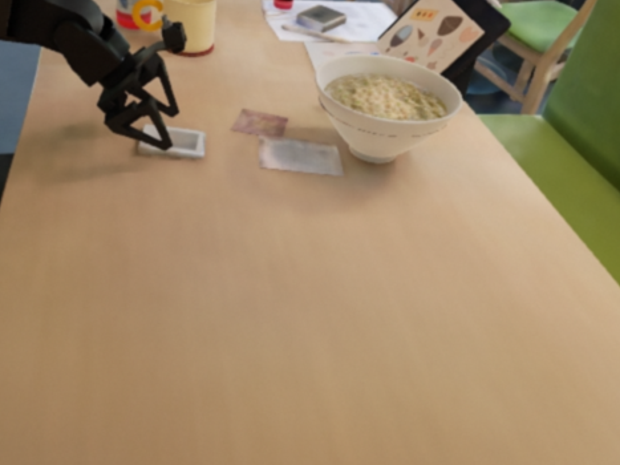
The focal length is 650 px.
Prompt: From the camera, how far is the small grey-white paper slip seen at x=276, y=153 (centimetres)?
Response: 92.9 centimetres

Prompt: Can you tell how much farther the camera is from the small dark grey box seen at x=320, y=15 than from the white bowl seen at x=363, y=109 (centimetres)?
Response: 42.3 centimetres

Prompt: What depth would a depth sensor at the camera report for pixel x=381, y=150 (centimetres)?
Response: 90.6 centimetres

Prompt: Using depth, how far is the small dark grey box seen at x=320, y=15 from the black tablet seen at x=489, y=19 (centimetres)?
Response: 36.4 centimetres

Prompt: Which has the lower depth value, the pinkish brown paper slip seen at x=279, y=122 or pixel x=337, y=40?
Response: The pinkish brown paper slip seen at x=279, y=122

Prompt: Figure out whether pixel x=619, y=13 or pixel x=175, y=9 is nearer the camera.
Response: Pixel x=175, y=9

Prompt: For this image, determine the depth of the cream mug seen at x=199, y=5. I need it in centimetres.
Response: 109.3 centimetres

